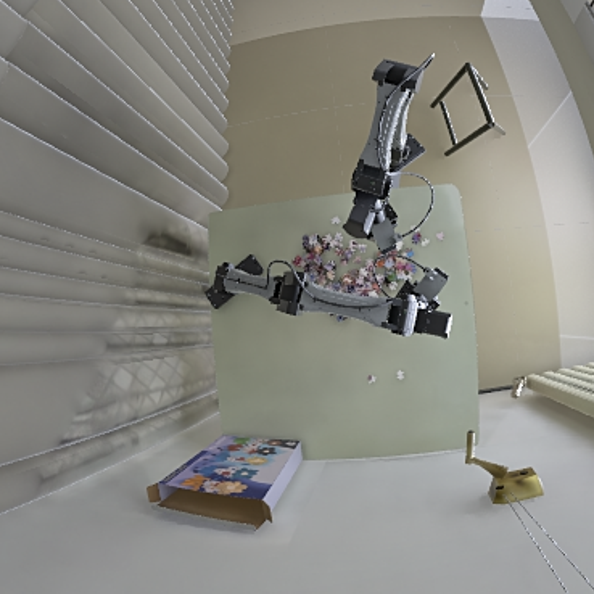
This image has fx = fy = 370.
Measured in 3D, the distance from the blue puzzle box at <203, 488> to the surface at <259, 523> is 15.2 centimeters.
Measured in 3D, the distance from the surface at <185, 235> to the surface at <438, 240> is 98.8 centimeters.
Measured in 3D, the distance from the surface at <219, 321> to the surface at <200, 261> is 58.8 centimeters.
